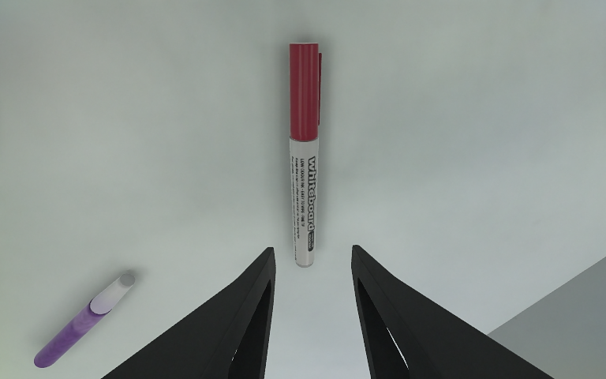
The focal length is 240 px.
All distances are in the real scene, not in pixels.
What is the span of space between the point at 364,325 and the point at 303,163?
0.083 m

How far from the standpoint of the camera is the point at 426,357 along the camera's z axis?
0.047 metres

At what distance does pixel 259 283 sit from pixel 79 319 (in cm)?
18.4

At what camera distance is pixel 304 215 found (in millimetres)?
154

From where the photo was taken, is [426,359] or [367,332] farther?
[367,332]

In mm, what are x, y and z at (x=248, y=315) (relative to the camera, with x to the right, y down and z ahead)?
(-16, 38, 71)

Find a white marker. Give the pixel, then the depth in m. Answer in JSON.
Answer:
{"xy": [302, 196], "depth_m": 0.146}

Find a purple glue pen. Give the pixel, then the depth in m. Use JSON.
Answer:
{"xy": [59, 342], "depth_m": 0.183}

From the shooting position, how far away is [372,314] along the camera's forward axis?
95mm

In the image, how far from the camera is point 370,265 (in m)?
0.088

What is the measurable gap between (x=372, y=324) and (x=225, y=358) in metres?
0.060

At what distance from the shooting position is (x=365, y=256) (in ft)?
0.317

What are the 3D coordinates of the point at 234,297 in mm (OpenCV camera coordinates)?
(-20, 31, 69)

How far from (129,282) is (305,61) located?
0.607 ft

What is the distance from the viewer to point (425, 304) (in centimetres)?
6.3

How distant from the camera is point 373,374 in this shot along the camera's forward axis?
0.279 ft

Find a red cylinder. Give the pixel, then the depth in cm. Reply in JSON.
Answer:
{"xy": [305, 74], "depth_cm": 11.0}

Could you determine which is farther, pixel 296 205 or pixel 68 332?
pixel 68 332

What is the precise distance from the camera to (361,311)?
97mm
